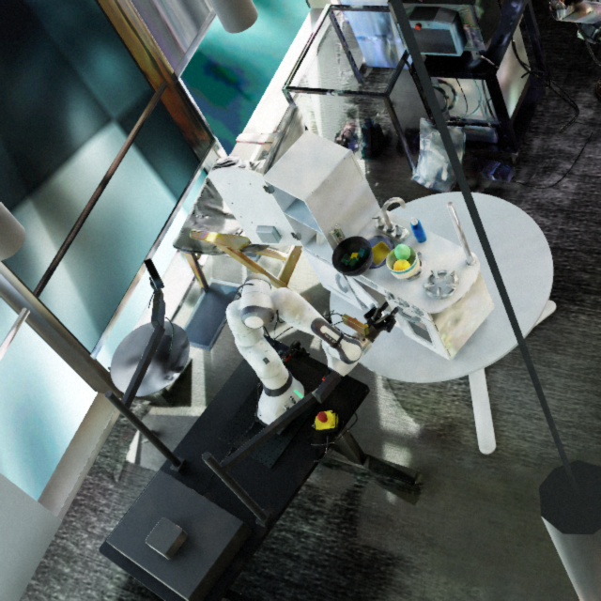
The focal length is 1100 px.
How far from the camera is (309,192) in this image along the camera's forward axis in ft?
13.913

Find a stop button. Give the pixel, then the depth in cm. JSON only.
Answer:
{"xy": [329, 424], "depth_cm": 437.4}

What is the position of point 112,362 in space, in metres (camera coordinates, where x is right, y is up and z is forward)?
(-0.978, -0.325, 5.718)

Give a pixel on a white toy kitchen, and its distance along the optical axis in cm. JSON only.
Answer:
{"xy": [305, 197], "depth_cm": 423.4}

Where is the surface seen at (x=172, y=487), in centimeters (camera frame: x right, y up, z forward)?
(-51.5, -75.2, 441.9)

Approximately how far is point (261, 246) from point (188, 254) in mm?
469

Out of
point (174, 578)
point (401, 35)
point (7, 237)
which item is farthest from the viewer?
point (401, 35)

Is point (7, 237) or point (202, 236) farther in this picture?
point (202, 236)

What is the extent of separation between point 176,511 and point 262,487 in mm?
353

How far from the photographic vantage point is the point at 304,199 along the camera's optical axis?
4.229 metres

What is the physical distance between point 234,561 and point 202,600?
0.620 feet

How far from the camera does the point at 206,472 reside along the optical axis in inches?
177.71

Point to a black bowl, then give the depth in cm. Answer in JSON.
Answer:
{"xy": [355, 241], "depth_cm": 444.4}

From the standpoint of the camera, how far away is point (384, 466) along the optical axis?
5.139 m

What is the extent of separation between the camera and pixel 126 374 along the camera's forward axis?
18.506 ft

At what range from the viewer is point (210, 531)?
424.3cm

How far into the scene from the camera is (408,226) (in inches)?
175.91

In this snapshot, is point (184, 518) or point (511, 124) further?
point (511, 124)

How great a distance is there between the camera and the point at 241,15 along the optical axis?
4056 millimetres

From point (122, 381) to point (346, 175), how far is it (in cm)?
191.9
